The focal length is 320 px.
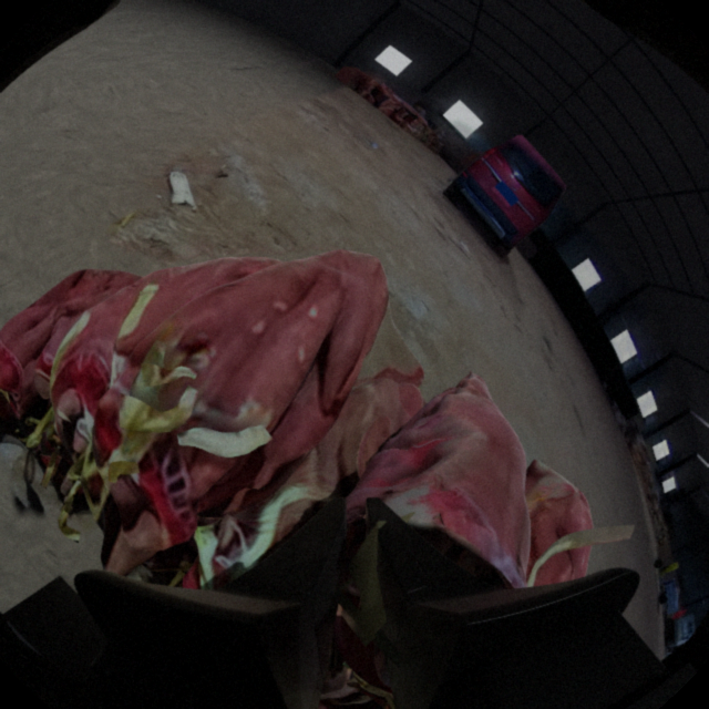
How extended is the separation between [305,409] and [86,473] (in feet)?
0.61

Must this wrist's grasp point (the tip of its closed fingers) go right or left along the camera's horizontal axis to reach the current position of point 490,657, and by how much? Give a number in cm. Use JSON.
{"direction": "right", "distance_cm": 1.7}

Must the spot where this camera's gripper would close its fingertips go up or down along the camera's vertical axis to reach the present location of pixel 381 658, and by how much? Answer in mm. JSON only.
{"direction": "down", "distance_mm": 88}

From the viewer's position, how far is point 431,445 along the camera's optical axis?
16.9 centimetres

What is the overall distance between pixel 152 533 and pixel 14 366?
36.4 centimetres

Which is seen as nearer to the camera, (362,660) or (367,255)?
(362,660)

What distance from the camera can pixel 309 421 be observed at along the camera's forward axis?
0.22 metres

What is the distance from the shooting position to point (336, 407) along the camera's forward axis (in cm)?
23.5

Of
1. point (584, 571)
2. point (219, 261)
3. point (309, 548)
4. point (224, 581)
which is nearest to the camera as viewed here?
point (309, 548)

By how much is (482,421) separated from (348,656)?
164 millimetres

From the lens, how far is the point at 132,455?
0.458ft

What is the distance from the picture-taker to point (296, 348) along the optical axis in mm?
193

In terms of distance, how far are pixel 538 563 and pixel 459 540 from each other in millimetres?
164

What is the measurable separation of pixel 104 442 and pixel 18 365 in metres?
0.33

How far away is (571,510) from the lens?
0.26m

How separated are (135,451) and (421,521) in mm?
148

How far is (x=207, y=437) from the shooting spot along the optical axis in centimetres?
14.1

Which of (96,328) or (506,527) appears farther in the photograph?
(96,328)

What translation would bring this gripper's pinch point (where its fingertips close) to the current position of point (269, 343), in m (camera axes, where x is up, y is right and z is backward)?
(0.057, -0.051, -0.094)

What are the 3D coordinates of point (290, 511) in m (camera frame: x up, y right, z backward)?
(-0.125, -0.051, -0.233)

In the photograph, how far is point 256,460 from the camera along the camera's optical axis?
0.20 m

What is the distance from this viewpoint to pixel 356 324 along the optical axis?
25.8 cm

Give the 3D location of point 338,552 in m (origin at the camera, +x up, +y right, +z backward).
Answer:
(-0.049, -0.004, -0.070)

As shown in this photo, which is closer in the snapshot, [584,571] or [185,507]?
[185,507]

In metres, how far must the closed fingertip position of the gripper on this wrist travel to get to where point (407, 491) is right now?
0.03

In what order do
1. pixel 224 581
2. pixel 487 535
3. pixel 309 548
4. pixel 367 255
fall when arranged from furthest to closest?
pixel 367 255
pixel 224 581
pixel 487 535
pixel 309 548

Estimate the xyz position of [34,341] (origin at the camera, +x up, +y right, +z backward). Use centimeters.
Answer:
(1.7, -42.1, -27.5)
